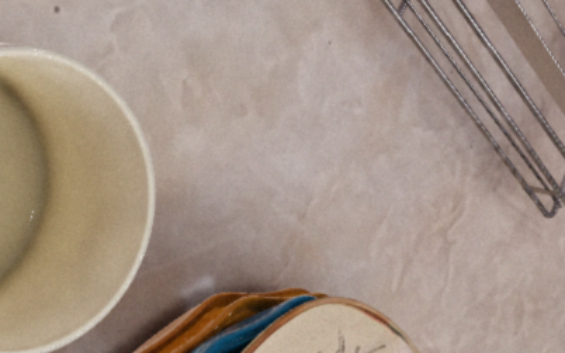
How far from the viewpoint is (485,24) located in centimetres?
55.1

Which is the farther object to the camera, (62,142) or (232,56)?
(232,56)

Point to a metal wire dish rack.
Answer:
(540, 56)

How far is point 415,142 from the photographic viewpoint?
1.678ft

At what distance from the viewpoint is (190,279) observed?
16.06 inches

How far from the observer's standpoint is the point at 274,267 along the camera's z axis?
1.453 feet

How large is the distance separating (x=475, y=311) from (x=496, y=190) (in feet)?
0.254

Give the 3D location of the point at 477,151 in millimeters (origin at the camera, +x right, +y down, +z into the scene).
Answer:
(120, -16, 553)

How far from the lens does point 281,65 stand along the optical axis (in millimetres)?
438

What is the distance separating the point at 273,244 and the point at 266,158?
43mm

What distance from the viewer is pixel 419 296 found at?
20.57 inches

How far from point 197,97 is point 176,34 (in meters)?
0.030

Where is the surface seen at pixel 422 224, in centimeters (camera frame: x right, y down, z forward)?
(8.1, 2.8, 52.0)

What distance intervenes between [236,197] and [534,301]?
277mm

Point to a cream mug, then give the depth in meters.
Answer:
[10,203], 0.339 meters

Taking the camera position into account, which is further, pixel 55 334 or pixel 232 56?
pixel 232 56

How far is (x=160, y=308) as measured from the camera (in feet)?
1.306

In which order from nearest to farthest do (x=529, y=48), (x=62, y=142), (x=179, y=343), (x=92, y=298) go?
(x=92, y=298) < (x=62, y=142) < (x=179, y=343) < (x=529, y=48)

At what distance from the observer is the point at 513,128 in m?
0.480
